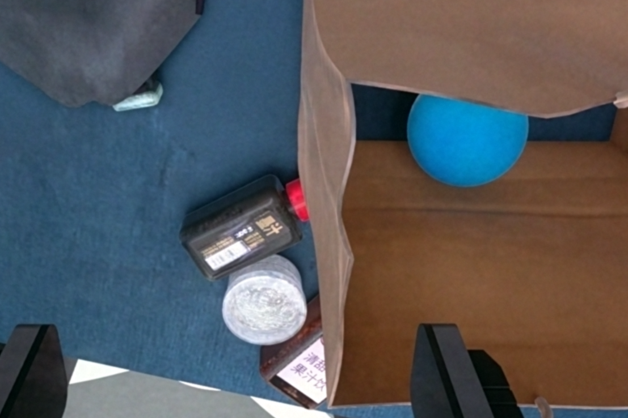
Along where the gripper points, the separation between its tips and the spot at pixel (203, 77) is 11.8 inches.
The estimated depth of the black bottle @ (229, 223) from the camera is 17.1 inches.
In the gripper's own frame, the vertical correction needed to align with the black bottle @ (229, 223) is 4.7 inches down.
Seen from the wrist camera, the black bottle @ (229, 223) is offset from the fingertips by 0.7 inches left.
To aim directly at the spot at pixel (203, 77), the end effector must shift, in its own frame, down.
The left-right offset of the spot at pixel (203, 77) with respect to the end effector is 1.3 inches left.
